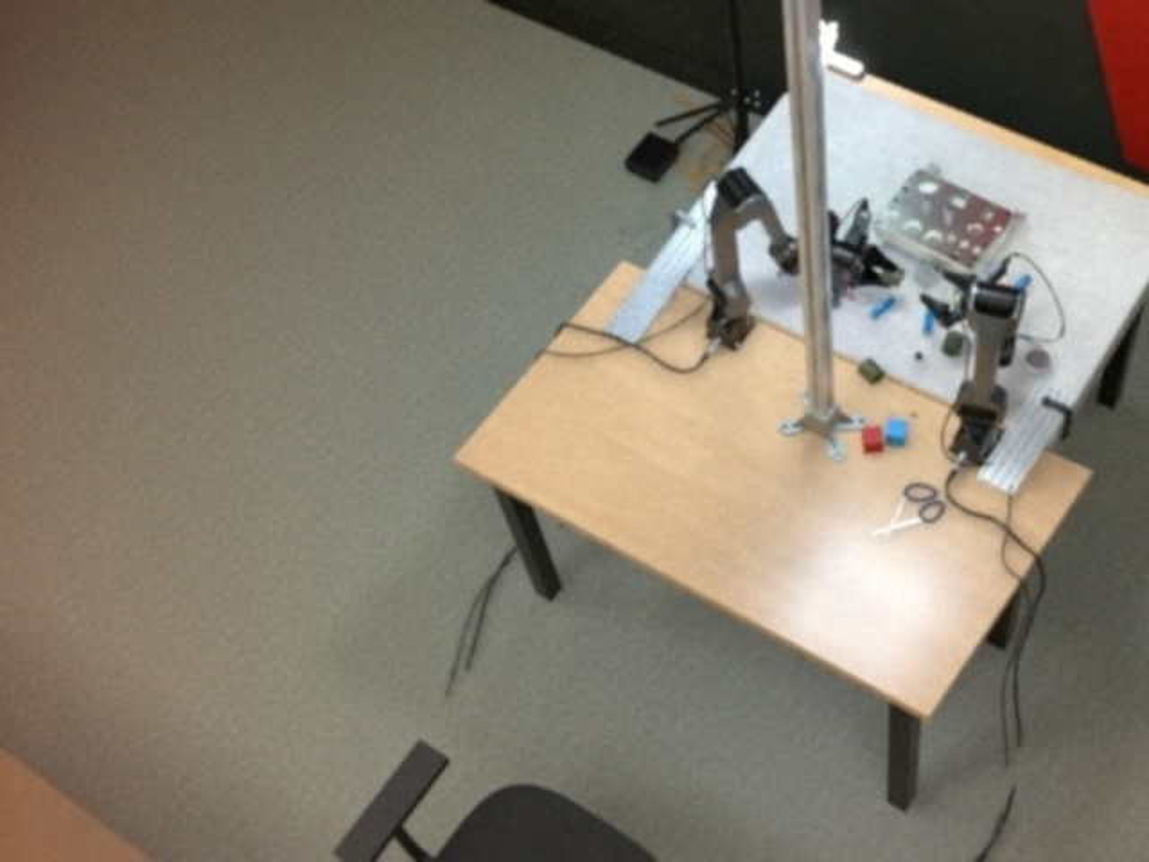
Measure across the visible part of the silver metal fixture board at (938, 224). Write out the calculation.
Actual span ≈ 25.4 cm
Endpoints: (892, 199), (994, 256)
Apparent span = √((994 - 892)² + (256 - 199)²) = 117 px
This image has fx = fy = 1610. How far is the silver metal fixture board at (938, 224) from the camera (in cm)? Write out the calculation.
Distance from the camera = focal length × actual span / apparent span = 1610 × 25.4 / 117 = 349.5 cm
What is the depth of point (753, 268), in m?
3.519
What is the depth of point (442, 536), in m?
4.099
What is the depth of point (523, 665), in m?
3.890
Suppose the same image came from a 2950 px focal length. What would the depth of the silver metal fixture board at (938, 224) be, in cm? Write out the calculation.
Distance from the camera = focal length × actual span / apparent span = 2950 × 25.4 / 117 = 640.4 cm
